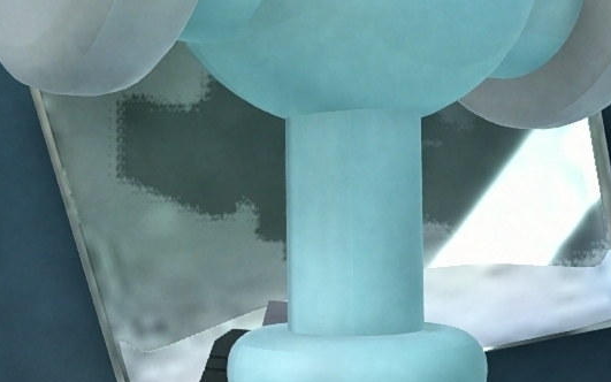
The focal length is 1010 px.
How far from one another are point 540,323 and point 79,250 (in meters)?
0.092

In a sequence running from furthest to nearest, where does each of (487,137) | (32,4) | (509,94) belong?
(487,137) > (509,94) > (32,4)

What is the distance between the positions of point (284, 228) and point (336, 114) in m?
0.097

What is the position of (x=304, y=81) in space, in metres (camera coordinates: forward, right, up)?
(0.094, 0.000, 0.010)

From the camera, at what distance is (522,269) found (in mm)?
196

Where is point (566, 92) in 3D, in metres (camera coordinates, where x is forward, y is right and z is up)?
(0.116, 0.030, 0.011)

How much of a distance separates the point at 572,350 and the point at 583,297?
0.086ft

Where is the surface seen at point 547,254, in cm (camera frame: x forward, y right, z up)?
(19.5, 4.6, -1.2)

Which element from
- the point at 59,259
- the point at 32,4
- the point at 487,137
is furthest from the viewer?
the point at 59,259

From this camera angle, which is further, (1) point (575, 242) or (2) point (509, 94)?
(1) point (575, 242)

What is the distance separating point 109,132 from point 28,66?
0.108m

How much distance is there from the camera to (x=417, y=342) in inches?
3.73

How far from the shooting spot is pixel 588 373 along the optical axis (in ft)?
0.721

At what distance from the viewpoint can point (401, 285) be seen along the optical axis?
0.325 ft

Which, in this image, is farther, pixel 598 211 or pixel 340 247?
pixel 598 211

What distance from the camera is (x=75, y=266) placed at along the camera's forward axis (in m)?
0.216

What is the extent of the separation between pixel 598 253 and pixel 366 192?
109 millimetres

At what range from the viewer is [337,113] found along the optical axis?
0.323 feet

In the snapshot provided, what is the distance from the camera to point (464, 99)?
0.128 m

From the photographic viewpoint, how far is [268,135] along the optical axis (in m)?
0.190

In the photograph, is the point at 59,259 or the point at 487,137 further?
the point at 59,259

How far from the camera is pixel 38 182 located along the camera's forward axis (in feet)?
0.695

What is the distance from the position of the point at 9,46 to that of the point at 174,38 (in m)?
0.015
